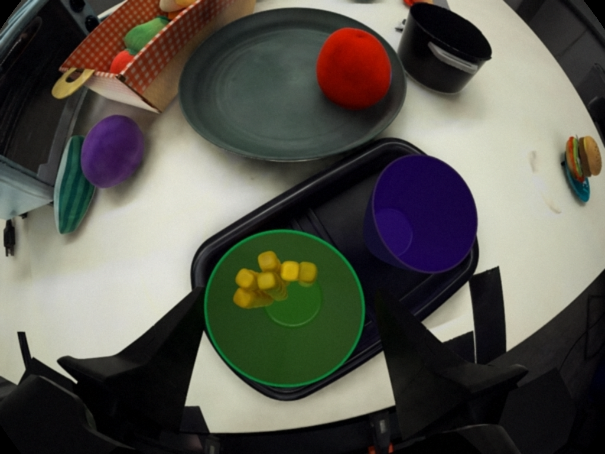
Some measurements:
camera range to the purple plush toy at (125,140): 20 centimeters
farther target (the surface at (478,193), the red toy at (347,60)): The surface at (478,193)
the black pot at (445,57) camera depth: 18 centimeters
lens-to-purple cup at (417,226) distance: 21 centimeters
